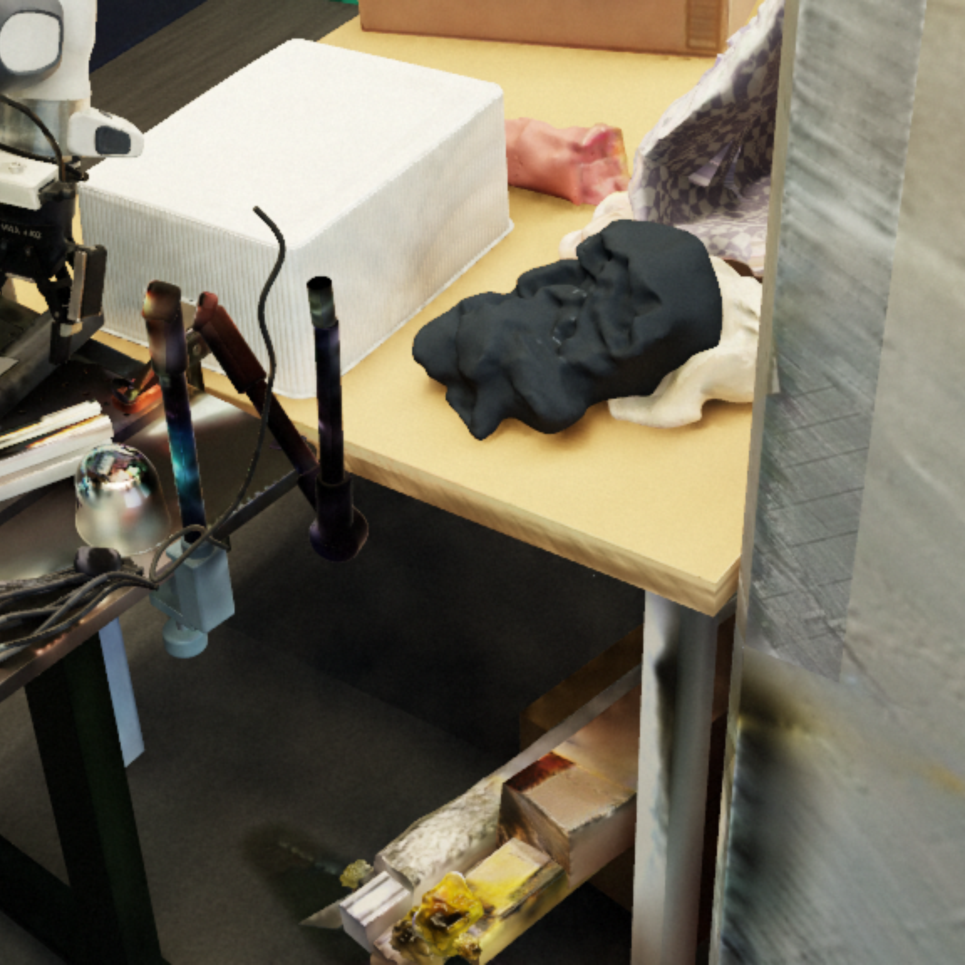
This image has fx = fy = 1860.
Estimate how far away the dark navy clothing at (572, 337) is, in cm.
164.2
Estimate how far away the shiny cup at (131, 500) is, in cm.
144.2
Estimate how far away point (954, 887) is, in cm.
149.8
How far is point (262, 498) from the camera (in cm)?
146.8
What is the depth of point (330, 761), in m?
2.378
